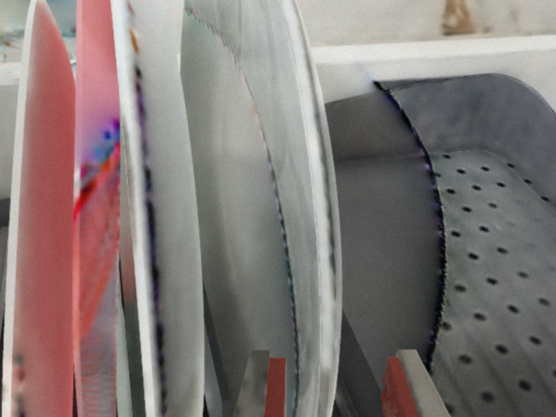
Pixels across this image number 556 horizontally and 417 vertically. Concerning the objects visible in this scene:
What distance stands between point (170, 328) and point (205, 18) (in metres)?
0.170

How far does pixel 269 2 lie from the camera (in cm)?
15.4

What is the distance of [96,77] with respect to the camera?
8.7 centimetres

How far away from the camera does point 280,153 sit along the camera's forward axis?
6.51 inches

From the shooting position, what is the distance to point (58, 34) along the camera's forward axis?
0.146m

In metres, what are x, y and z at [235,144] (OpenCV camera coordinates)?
(-0.018, -0.027, 0.219)

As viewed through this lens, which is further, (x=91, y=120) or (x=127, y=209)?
(x=127, y=209)

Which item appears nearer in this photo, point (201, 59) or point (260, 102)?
point (260, 102)

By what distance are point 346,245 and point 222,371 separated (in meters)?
0.128

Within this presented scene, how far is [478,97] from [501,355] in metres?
0.185

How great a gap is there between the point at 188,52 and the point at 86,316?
19.3 cm

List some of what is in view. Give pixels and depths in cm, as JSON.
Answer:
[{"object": "thin red slab", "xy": [93, 403], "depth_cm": 9.3}]

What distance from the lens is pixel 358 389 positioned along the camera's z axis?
0.769ft

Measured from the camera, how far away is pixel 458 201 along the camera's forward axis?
0.324 m

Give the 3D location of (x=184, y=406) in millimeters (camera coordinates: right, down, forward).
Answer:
(-18, 38, 101)

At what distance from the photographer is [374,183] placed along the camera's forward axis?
1.093 feet

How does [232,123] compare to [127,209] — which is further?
[127,209]

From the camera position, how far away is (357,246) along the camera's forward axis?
28.8cm
